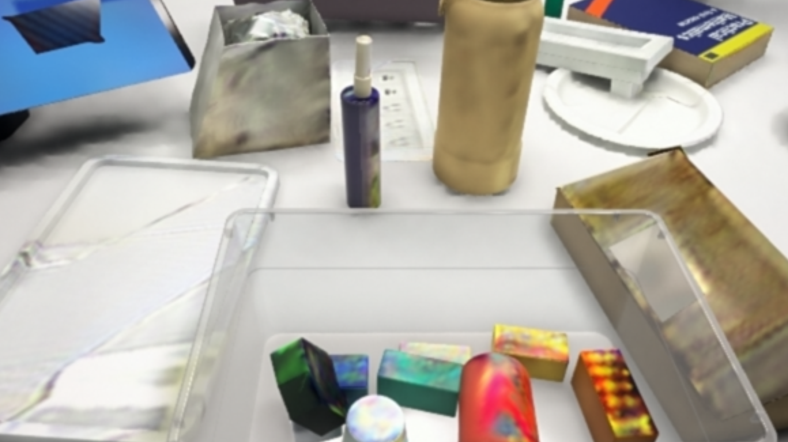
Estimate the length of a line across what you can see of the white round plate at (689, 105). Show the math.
Physical span ≈ 21.8 cm
Endpoints: (551, 109), (721, 107)
Span in the image = √((721 - 551)² + (109 - 107)²) = 170 px
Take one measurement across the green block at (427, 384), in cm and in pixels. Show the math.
Physical span ≈ 6.0 cm
Endpoints: (377, 374), (459, 391)
Span in the image = √((459 - 377)² + (391 - 374)²) = 84 px
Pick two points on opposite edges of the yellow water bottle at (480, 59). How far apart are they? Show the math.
Physical span ≈ 8.9 cm
Endpoints: (442, 58), (535, 62)
Span in the image = √((535 - 442)² + (62 - 58)²) = 93 px
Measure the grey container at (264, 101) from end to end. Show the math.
Physical span ≈ 17.0 cm
Endpoints: (252, 2), (266, 150)
Span in the image = √((266 - 252)² + (150 - 2)²) = 149 px
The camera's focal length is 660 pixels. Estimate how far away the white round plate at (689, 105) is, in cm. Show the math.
Depth = focal length · physical span / span in the image = 660 · 21.8 / 170 = 84.6 cm
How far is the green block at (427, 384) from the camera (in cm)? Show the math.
Depth = focal length · physical span / span in the image = 660 · 6.0 / 84 = 47.1 cm
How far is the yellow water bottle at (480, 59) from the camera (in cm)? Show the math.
Depth = focal length · physical span / span in the image = 660 · 8.9 / 93 = 63.2 cm
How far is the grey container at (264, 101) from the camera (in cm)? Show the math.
Depth = focal length · physical span / span in the image = 660 · 17.0 / 149 = 75.3 cm
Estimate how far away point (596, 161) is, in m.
0.761
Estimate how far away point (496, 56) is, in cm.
60.5
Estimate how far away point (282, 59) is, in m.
0.699
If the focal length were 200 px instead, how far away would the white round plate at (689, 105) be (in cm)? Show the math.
Depth = focal length · physical span / span in the image = 200 · 21.8 / 170 = 25.6 cm
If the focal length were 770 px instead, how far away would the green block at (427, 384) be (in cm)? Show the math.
Depth = focal length · physical span / span in the image = 770 · 6.0 / 84 = 55.0 cm
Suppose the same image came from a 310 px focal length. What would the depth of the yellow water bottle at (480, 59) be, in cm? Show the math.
Depth = focal length · physical span / span in the image = 310 · 8.9 / 93 = 29.7 cm
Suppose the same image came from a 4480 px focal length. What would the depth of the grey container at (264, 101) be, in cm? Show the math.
Depth = focal length · physical span / span in the image = 4480 · 17.0 / 149 = 511.1 cm
